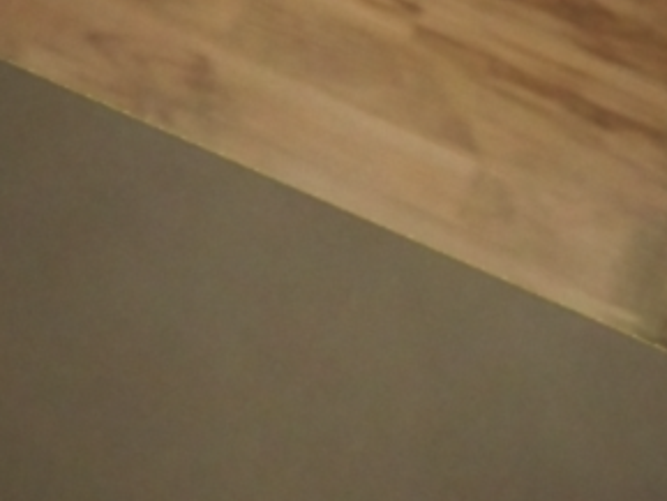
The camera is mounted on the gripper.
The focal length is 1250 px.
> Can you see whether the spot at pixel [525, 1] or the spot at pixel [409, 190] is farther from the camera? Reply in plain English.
The spot at pixel [525, 1] is the farther one.
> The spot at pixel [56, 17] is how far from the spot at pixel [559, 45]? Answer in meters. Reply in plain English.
Around 0.78 metres.
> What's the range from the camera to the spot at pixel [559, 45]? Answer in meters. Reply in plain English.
That's 2.00 metres.
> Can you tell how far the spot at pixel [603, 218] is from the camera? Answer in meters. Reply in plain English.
Close to 1.79 metres.
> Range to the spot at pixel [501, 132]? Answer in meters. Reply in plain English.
1.85 metres or so.
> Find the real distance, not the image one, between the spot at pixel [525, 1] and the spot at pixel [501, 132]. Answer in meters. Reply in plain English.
I'd say 0.31 metres.
